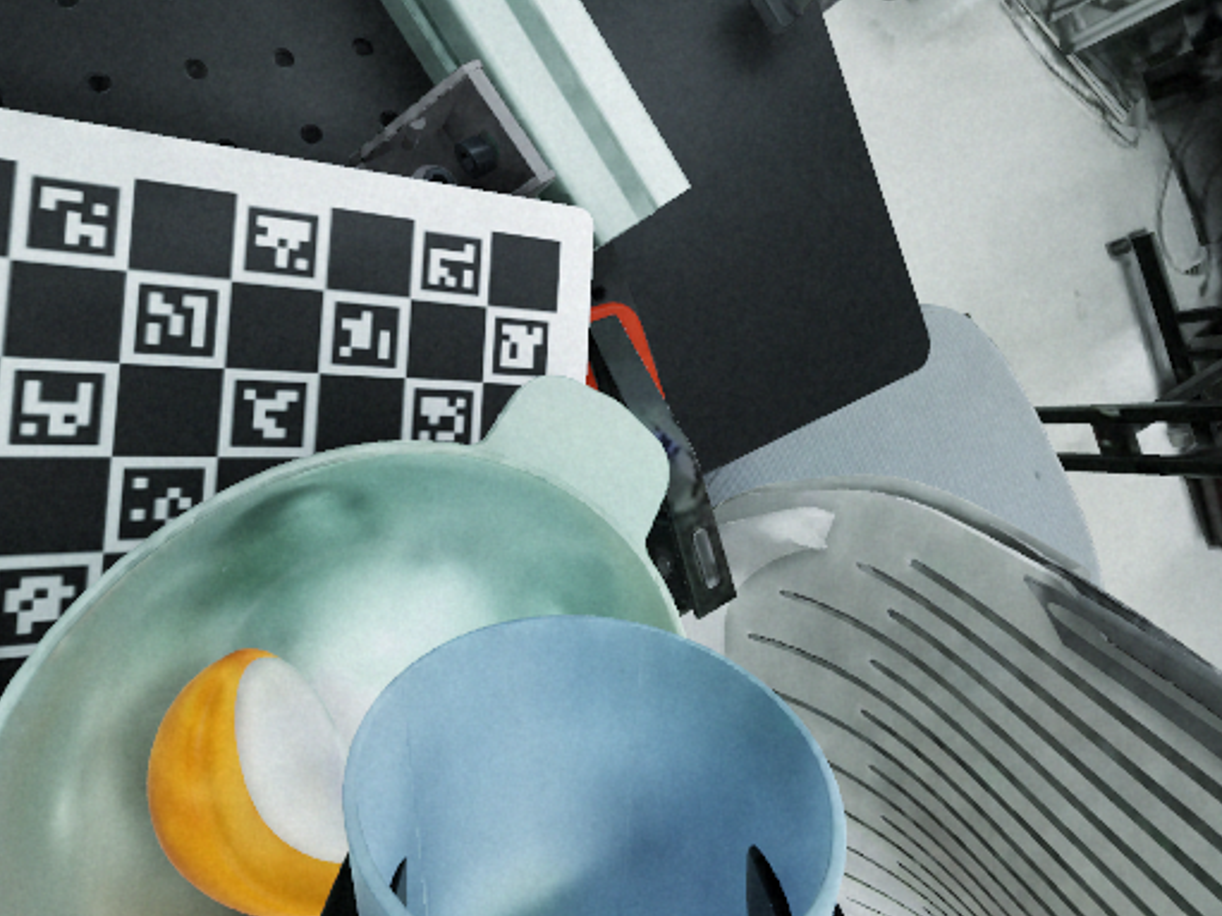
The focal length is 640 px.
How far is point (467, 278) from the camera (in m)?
0.17
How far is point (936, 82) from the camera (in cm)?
148.8
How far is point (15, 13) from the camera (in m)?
0.17
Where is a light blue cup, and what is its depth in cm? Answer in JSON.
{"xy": [603, 756], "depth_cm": 8.9}
